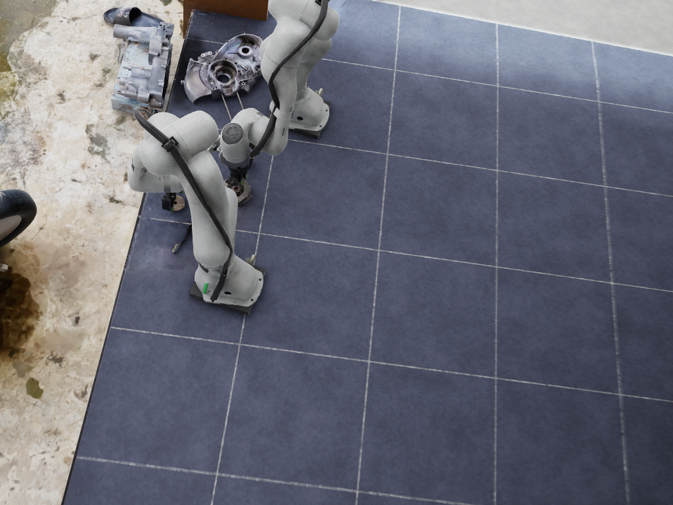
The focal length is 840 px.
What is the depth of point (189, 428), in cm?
253.7
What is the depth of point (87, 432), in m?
2.494
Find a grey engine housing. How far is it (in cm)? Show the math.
Location: (237, 63)
Edges: (199, 56), (255, 83)
Apparent size = √((255 - 199)² + (83 - 56)²) = 62 px
Real size ≈ 24.8 cm
Distance from the camera = focal length · real size / apparent size = 840 · 24.8 / 62 = 336.0 cm
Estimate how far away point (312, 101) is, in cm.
308.5
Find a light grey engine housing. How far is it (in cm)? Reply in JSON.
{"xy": [148, 80], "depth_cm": 317.9}
